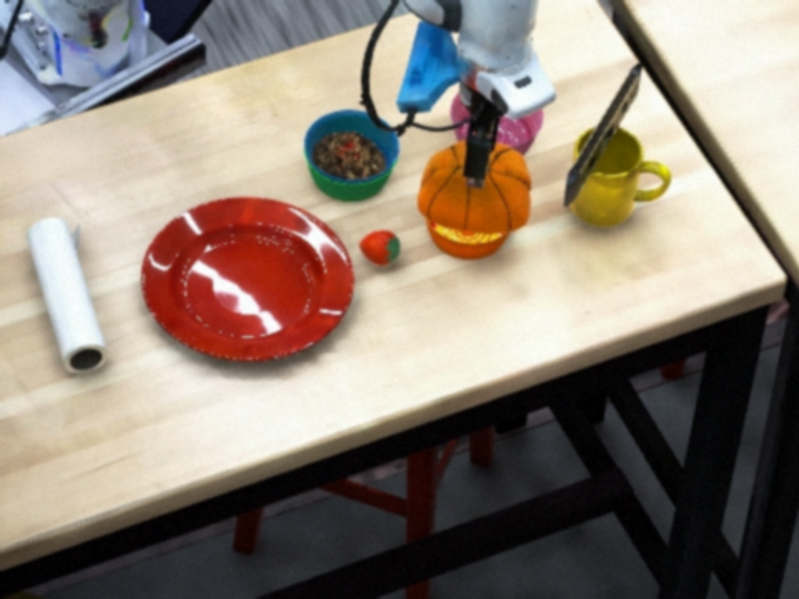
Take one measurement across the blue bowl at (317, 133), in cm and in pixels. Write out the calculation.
Physical size ≈ 11.8 cm
Edge pixels: (305, 147), (399, 147)
Size in the image = 399 - 305 = 94 px
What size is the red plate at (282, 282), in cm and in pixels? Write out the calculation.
Physical size ≈ 25.9 cm
Edge pixels: (141, 278), (354, 278)
Size in the image = 354 - 141 = 213 px
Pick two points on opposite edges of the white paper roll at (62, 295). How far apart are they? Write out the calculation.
Physical size ≈ 5.3 cm
Edge pixels: (45, 300), (88, 290)
Size in the image = √((88 - 45)² + (300 - 290)²) = 44 px
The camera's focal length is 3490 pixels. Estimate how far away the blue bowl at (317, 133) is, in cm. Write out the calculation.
Depth = focal length · physical size / size in the image = 3490 · 11.8 / 94 = 438.1 cm
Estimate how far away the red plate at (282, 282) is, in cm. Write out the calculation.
Depth = focal length · physical size / size in the image = 3490 · 25.9 / 213 = 424.4 cm
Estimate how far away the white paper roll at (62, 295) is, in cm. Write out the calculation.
Depth = focal length · physical size / size in the image = 3490 · 5.3 / 44 = 420.4 cm
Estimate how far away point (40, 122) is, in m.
4.64
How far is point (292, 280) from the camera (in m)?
4.30
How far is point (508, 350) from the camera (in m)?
4.26
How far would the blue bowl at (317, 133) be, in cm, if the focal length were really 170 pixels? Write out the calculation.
Depth = focal length · physical size / size in the image = 170 · 11.8 / 94 = 21.3 cm
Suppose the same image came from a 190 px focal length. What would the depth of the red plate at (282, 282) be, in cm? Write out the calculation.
Depth = focal length · physical size / size in the image = 190 · 25.9 / 213 = 23.1 cm
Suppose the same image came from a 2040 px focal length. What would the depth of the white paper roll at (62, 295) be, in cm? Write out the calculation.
Depth = focal length · physical size / size in the image = 2040 · 5.3 / 44 = 245.7 cm
